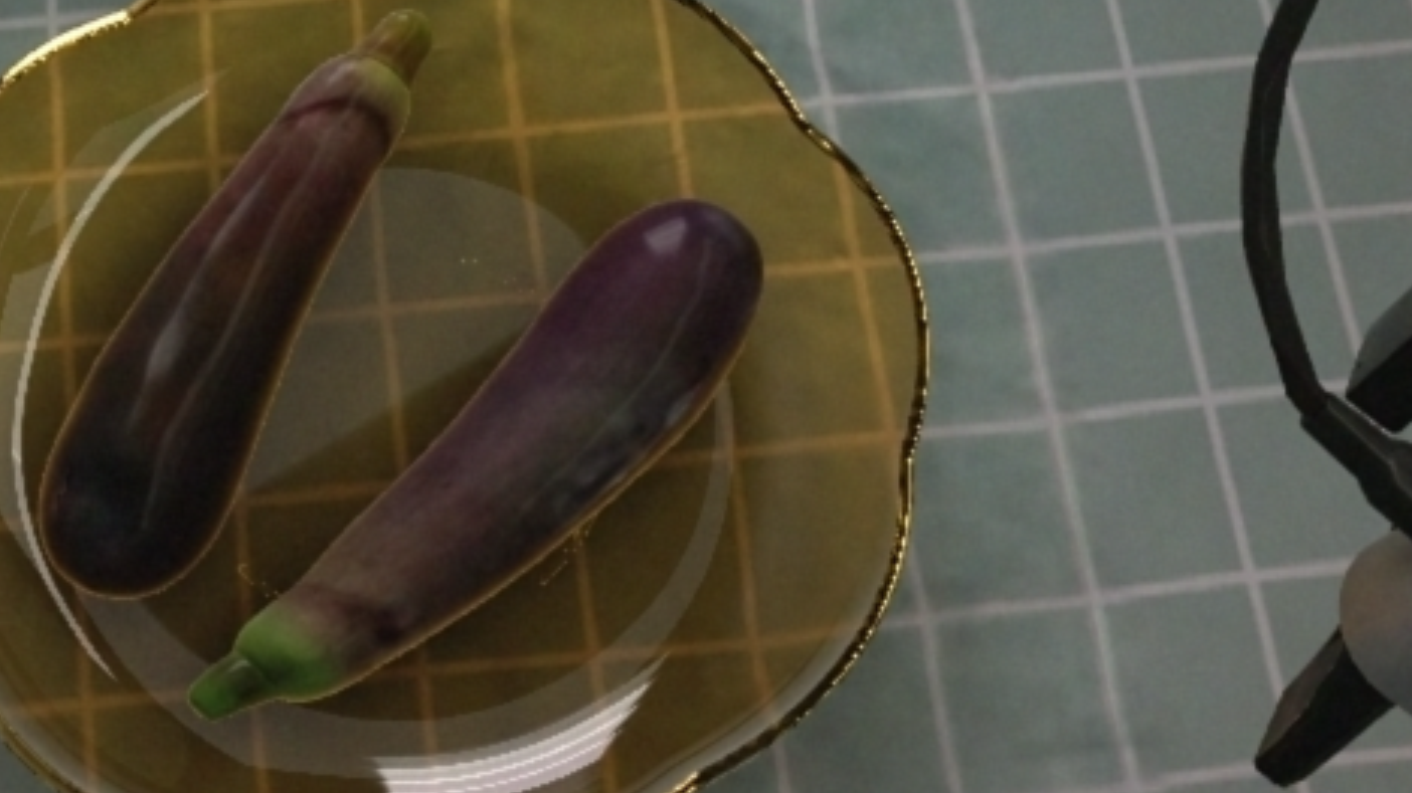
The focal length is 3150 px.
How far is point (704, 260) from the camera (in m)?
0.726
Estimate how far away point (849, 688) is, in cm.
73.4
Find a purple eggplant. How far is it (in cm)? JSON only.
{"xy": [653, 293], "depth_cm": 72.2}
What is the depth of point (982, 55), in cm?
81.7
